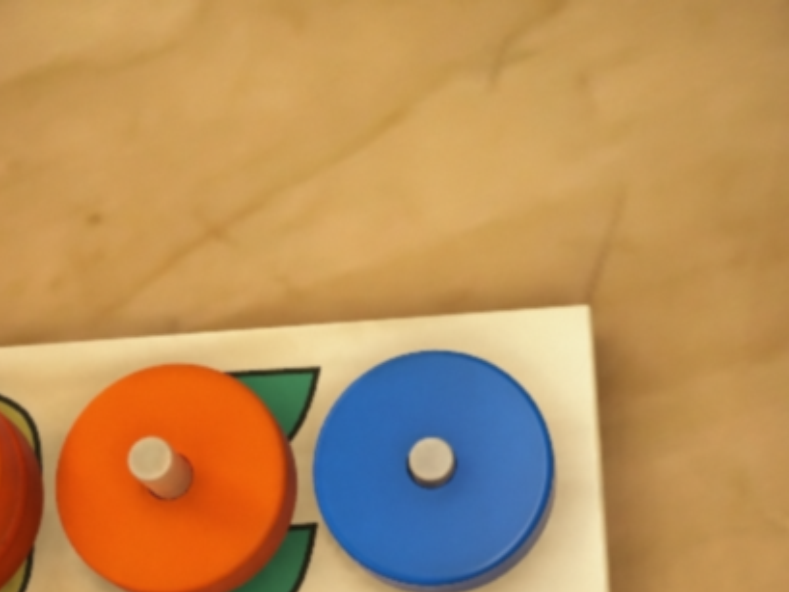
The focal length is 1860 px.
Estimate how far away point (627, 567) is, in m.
0.294
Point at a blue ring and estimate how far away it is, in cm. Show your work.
Location: (375, 481)
Endpoints: (350, 385), (522, 557)
Size in the image = sqrt((522 - 350)^2 + (557 - 385)^2) = 243 px
Actual size: about 3.7 cm
Distance = focal length * actual size / size in the image = 1860 * 3.7 / 243 = 28.3 cm
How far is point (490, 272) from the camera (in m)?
0.311
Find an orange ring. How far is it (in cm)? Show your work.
Location: (99, 506)
Endpoints: (92, 568), (262, 399)
Size in the image = sqrt((262 - 92)^2 + (568 - 399)^2) = 240 px
Actual size: about 3.6 cm
Distance = focal length * actual size / size in the image = 1860 * 3.6 / 240 = 27.9 cm
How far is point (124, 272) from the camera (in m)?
0.321
